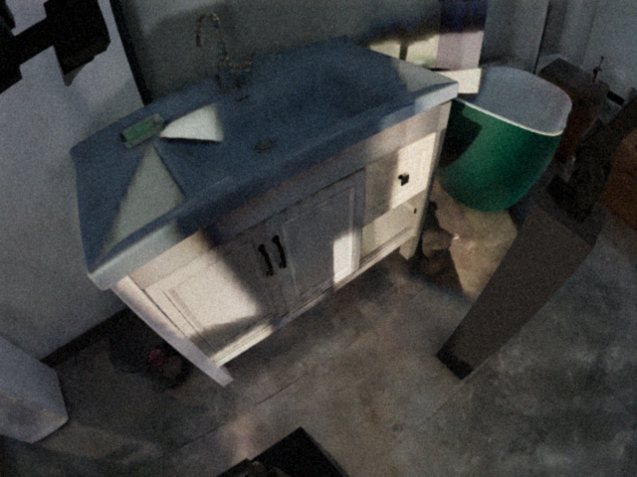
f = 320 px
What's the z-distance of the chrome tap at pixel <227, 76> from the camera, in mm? Estimated at 809 mm.
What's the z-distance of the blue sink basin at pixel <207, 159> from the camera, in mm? Estimated at 849 mm.
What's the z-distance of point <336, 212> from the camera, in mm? Estimated at 837 mm.
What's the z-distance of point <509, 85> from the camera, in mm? Estimated at 1680 mm.
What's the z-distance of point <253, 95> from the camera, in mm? Estimated at 872 mm.
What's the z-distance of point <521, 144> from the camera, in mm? Estimated at 950 mm.
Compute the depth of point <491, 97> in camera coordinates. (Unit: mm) 1732 mm from the camera.
